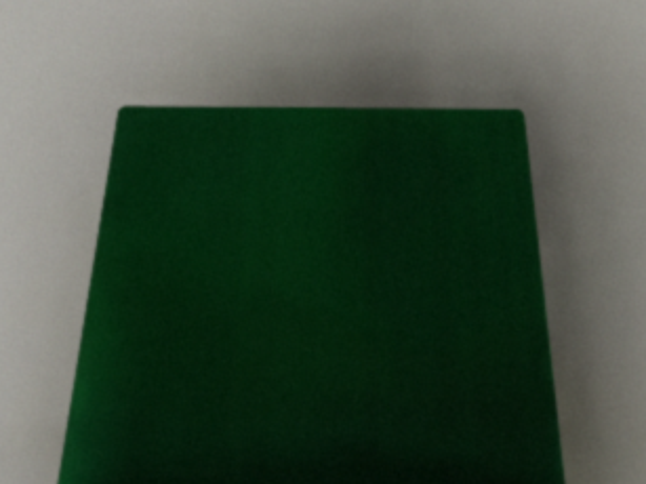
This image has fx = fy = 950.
(1) how much further back is the spot at (598,87) compared to the spot at (272,308)
Give it in mm.
Solution: 147mm
(2) From this vantage point, how far off is the green block at (377,268)? Give it in mm.
Solution: 104mm
(3) Find the distance between the spot at (184,466) and the camera. Give it in mm.
Solution: 93mm
(4) Tell me: the spot at (41,308) or the spot at (274,371), which is nearer the camera?
Solution: the spot at (274,371)
(5) How much greater is the camera distance to the spot at (59,228) than to the spot at (53,482)? Give it in mm.
Solution: 33mm
(6) What distance separates the green block at (377,268) from the spot at (59,228)? Give it in mm.
Solution: 142mm
